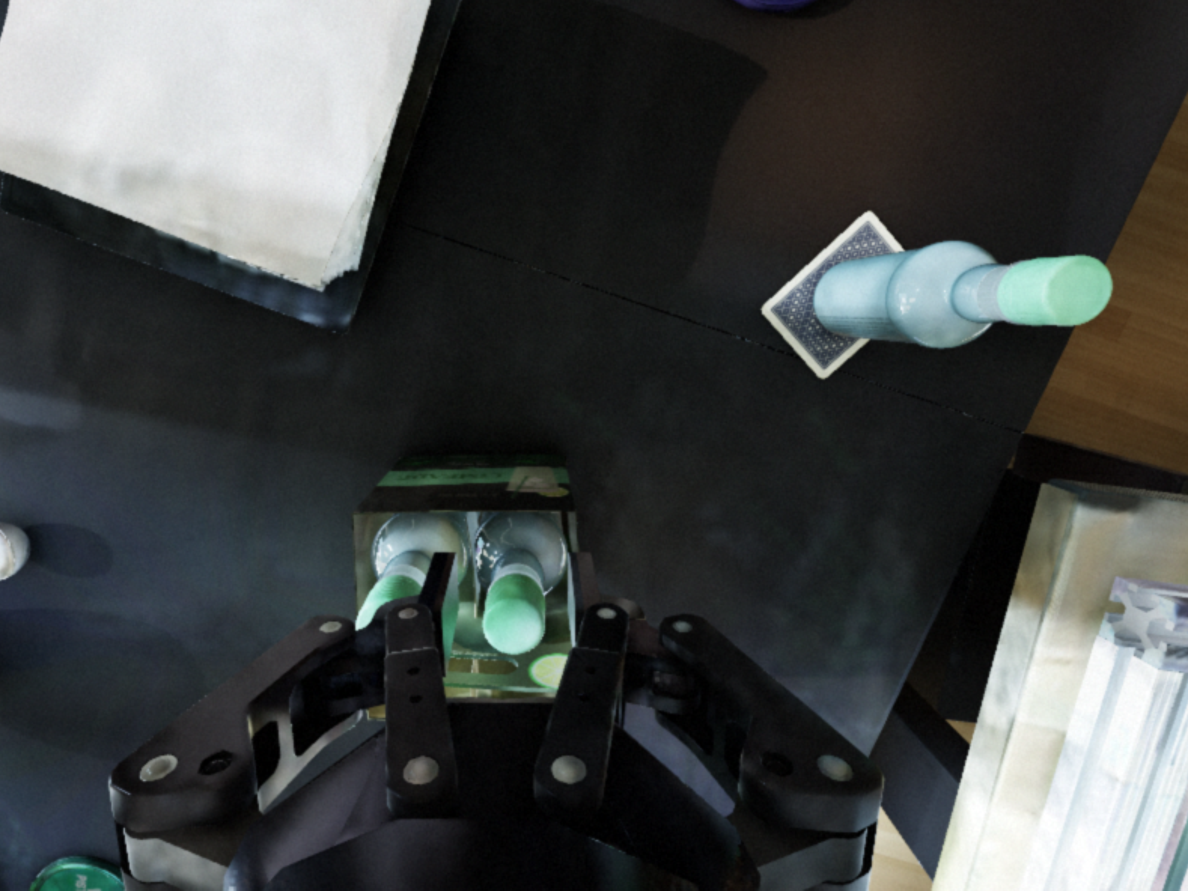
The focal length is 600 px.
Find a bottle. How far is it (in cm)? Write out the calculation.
Position in the image: (928, 303)
Edge pixels: (919, 248), (919, 345)
Apparent size = 345 − 248 = 97 px
Actual size ≈ 4.5 cm
Depth = focal length × actual size / apparent size = 600 × 4.5 / 97 = 27.8 cm
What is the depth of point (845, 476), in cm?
40.0
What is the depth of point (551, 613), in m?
0.302
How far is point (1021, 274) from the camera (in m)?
0.228
